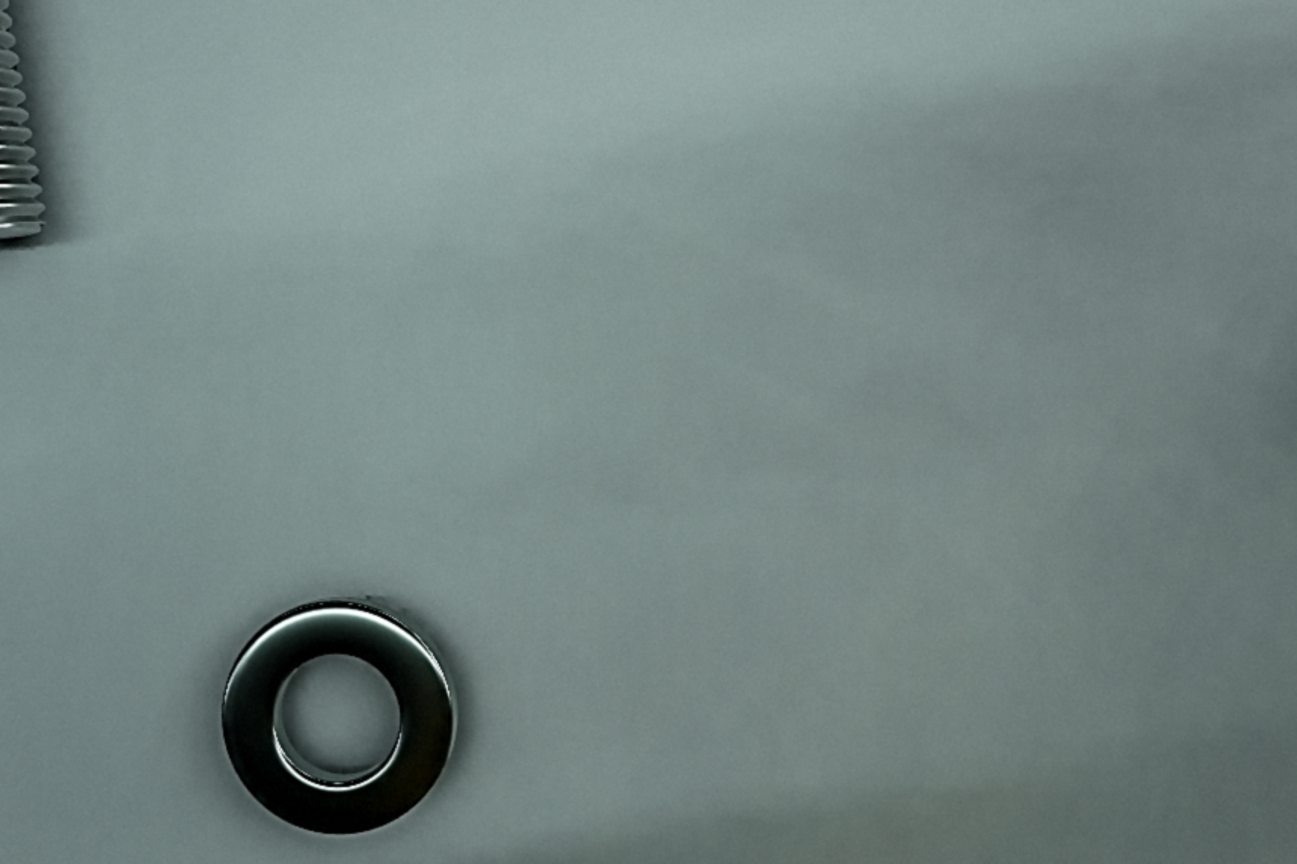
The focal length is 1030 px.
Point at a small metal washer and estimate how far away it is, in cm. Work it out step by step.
Position in the image: (410, 771)
Endpoints: (255, 799), (423, 631)
Size in pixels = sqrt((423 - 255)^2 + (799 - 631)^2) = 238 px
Real size ≈ 2.0 cm
Depth = focal length * real size / size in pixels = 1030 * 2.0 / 238 = 8.7 cm
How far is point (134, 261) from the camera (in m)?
0.087
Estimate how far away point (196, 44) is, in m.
0.087
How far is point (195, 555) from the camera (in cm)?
8.8
